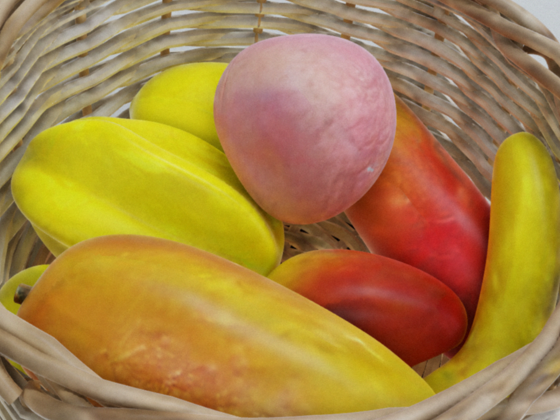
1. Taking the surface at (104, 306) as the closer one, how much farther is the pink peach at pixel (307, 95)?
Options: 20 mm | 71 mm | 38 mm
38 mm
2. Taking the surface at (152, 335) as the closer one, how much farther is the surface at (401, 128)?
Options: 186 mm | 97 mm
97 mm
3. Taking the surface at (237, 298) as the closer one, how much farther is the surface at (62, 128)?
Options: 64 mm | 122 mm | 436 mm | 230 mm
64 mm
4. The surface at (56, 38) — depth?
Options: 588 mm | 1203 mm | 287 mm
287 mm
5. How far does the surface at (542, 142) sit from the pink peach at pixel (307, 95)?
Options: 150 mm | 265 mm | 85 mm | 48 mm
85 mm
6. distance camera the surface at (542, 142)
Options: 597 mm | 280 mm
280 mm
